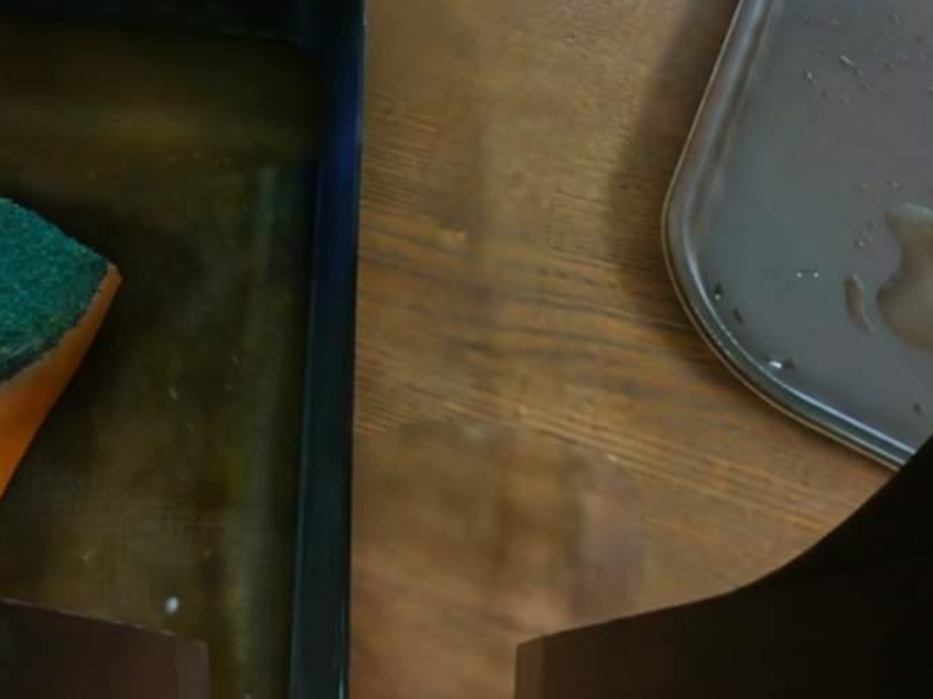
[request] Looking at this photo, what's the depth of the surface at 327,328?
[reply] About 18 cm
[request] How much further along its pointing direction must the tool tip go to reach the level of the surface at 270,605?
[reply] About 6 cm
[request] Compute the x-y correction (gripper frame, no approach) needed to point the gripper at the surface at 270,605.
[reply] Left 2 cm and down 4 cm
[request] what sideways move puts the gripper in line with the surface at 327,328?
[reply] Left 1 cm
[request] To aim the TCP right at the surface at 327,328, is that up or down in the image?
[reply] Up
